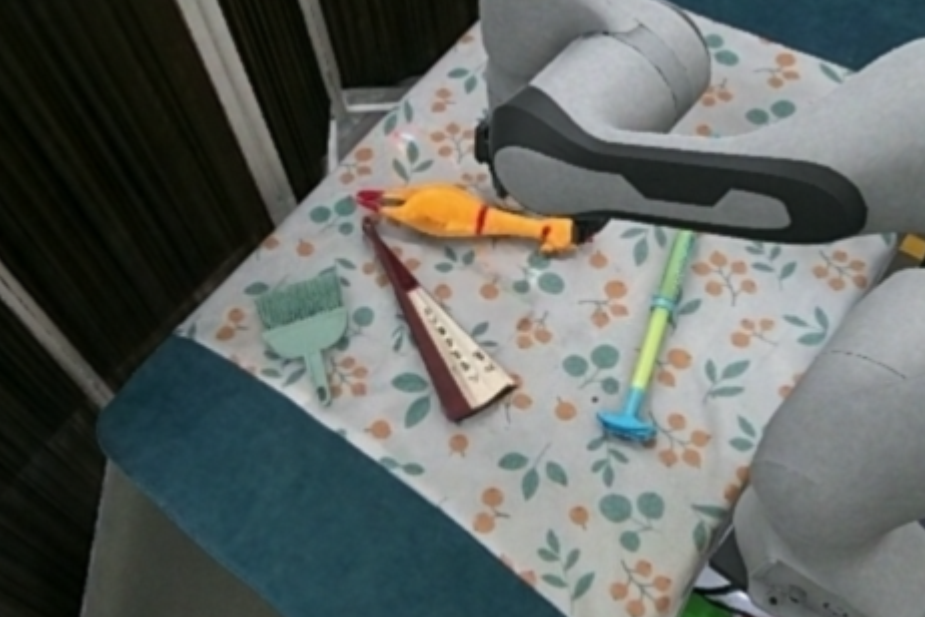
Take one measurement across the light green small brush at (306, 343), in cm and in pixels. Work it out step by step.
True span: about 9.5 cm
Edges: (274, 351), (343, 335)
Span in pixels = sqrt((343 - 274)^2 + (351 - 335)^2) = 71 px
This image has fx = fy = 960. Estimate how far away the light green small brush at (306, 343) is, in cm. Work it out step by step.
Distance from the camera = focal length * true span / span in pixels = 960 * 9.5 / 71 = 128.5 cm
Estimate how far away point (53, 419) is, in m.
1.733
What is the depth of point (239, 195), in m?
1.853
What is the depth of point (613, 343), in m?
1.212
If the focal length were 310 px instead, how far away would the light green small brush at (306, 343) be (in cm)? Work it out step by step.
Distance from the camera = focal length * true span / span in pixels = 310 * 9.5 / 71 = 41.5 cm
